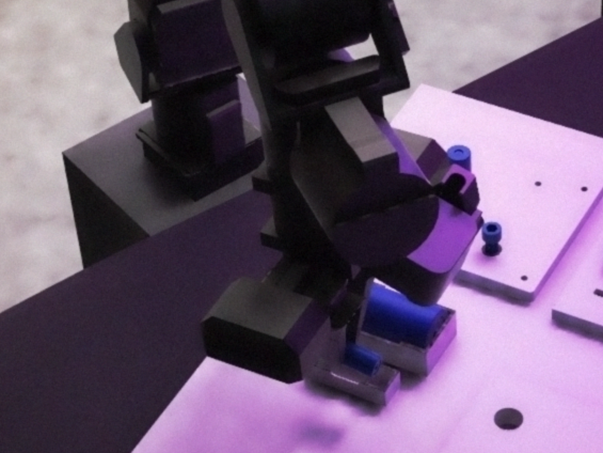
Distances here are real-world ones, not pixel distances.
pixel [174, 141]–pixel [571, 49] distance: 1 ft
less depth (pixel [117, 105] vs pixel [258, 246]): Pixel [258, 246]
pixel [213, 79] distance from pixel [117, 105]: 4 ft
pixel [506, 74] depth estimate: 5 ft
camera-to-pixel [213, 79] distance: 5 ft
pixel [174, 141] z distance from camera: 5 ft
